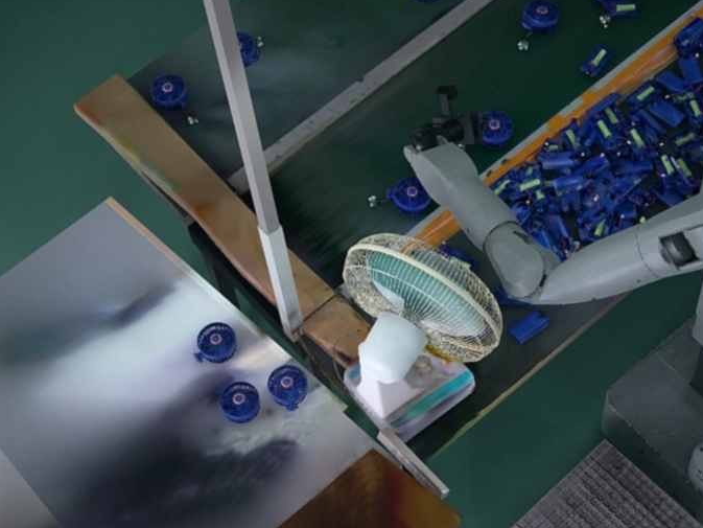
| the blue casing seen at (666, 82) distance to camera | 381 centimeters |
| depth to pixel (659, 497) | 377 centimeters |
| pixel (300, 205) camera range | 373 centimeters |
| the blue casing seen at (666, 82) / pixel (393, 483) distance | 122 centimeters |
